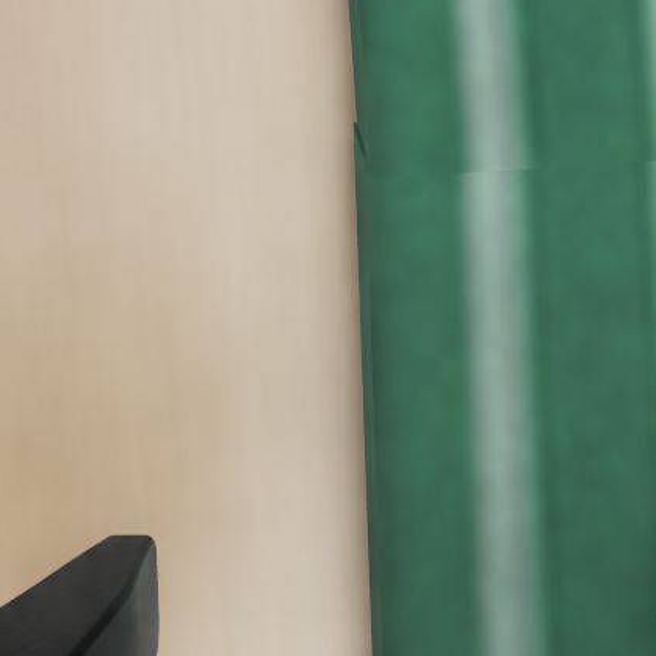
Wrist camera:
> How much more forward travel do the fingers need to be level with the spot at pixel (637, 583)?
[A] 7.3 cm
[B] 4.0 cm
B
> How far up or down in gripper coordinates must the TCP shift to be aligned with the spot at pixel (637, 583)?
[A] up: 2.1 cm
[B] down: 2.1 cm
B
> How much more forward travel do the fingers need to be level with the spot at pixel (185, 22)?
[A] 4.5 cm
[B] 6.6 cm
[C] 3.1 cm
B
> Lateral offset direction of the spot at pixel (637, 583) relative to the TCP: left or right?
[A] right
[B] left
A
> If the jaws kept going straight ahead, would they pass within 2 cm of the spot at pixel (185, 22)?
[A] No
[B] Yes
A
